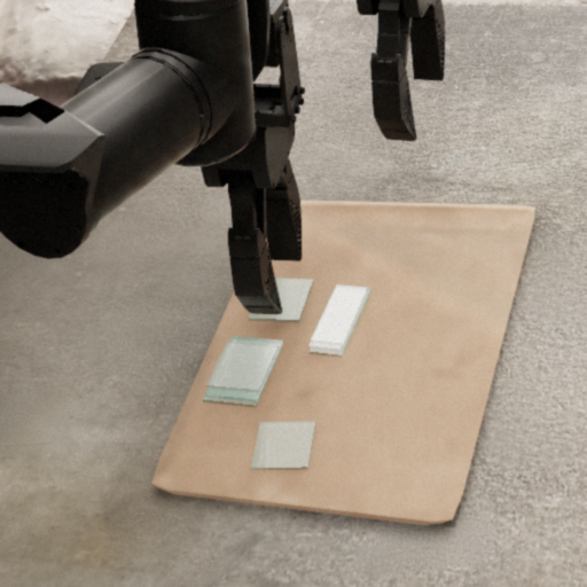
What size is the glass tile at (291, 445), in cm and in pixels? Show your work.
Actual size ~ 4.4 cm
Opposite edges: (255, 445), (311, 445)
Size in the image = 311 - 255 = 56 px
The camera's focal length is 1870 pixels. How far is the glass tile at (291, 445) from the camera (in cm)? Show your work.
Depth = focal length * actual size / size in the image = 1870 * 4.4 / 56 = 146.9 cm
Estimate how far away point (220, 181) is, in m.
1.450
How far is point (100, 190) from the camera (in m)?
1.169
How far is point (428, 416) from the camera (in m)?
1.446
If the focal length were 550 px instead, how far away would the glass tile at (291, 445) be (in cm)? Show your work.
Depth = focal length * actual size / size in the image = 550 * 4.4 / 56 = 43.2 cm
